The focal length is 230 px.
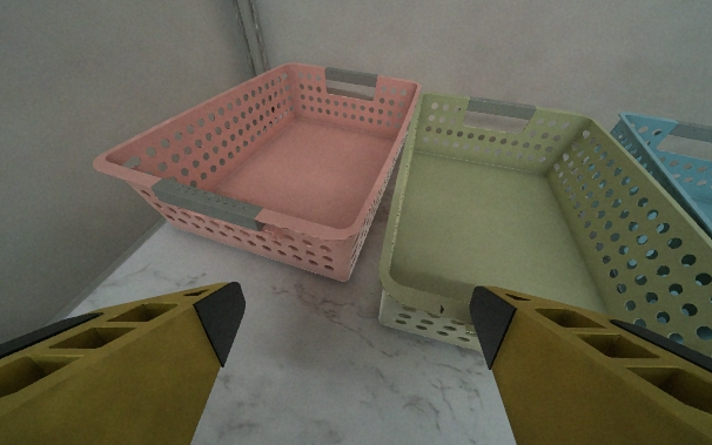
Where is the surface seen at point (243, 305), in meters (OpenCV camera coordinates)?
(-0.045, 0.034, 0.095)

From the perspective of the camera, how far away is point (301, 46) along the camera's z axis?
0.388 metres

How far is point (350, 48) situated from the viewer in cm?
37.3

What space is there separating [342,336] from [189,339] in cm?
13.2

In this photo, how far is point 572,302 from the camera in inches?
7.85

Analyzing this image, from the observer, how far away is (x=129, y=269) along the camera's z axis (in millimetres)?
217

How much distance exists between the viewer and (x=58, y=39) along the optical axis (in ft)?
0.660

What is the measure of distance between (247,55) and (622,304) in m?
0.571

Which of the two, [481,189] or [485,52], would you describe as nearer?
[481,189]

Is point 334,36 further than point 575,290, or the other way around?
point 334,36

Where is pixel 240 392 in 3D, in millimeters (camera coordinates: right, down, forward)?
(-77, 114, 158)

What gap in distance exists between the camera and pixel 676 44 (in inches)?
10.94

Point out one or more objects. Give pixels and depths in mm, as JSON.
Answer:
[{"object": "pink basket", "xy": [303, 193], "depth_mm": 284}, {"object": "green basket", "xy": [475, 202], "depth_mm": 282}]

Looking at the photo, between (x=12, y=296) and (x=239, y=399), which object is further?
(x=12, y=296)

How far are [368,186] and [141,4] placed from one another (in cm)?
30.5

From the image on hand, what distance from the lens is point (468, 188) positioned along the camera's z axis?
300 millimetres

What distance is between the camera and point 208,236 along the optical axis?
0.762 ft

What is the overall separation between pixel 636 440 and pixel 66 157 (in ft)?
1.219
